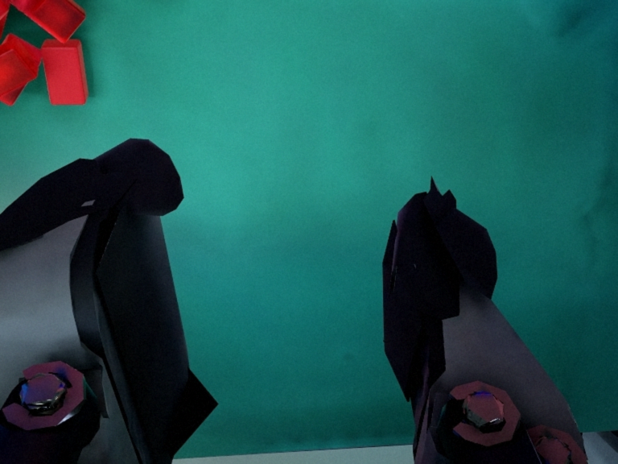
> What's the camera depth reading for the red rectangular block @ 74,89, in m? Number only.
0.235
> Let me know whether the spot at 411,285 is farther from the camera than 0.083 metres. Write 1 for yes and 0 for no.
1
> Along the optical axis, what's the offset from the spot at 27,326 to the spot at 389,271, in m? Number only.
0.036
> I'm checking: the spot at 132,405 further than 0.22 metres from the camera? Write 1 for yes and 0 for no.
0
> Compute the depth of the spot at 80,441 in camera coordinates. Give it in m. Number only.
0.075
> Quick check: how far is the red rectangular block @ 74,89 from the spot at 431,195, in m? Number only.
0.160
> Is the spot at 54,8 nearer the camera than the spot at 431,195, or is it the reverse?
spot at 431,195
